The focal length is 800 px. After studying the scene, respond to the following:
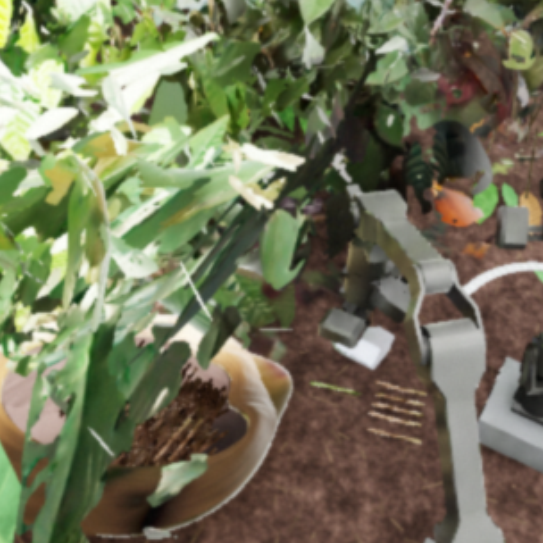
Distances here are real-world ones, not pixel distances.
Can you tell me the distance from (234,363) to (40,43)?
547 millimetres

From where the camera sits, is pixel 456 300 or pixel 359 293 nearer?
pixel 456 300

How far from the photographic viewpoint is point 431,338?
897 millimetres

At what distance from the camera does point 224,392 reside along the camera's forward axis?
1.223 m

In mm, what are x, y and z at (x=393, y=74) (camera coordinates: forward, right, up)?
(1168, 177, 280)

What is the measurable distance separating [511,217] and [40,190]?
68.4 centimetres

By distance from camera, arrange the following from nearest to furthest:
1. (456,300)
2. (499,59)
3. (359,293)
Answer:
(456,300)
(359,293)
(499,59)

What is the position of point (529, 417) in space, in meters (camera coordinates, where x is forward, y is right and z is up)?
(1.195, 0.397, -0.224)

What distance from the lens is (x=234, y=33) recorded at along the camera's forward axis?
3.817ft

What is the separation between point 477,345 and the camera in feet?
2.966

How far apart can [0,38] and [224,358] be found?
1.579 ft

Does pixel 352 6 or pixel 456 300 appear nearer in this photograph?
pixel 456 300

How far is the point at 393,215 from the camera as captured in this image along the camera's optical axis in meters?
1.052

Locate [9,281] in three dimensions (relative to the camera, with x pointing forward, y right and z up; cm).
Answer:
(83.7, -26.5, -1.2)

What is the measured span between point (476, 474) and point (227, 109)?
60.6 cm

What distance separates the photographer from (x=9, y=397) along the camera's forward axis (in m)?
1.227

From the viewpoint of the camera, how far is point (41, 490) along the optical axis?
38.77 inches

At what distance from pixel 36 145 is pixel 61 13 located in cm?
18.6

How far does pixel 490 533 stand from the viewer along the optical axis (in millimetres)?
911

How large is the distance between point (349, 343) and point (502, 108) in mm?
577

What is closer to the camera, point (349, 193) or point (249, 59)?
point (249, 59)

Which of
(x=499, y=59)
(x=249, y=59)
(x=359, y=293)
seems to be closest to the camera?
(x=249, y=59)

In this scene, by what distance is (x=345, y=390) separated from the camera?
1279 mm
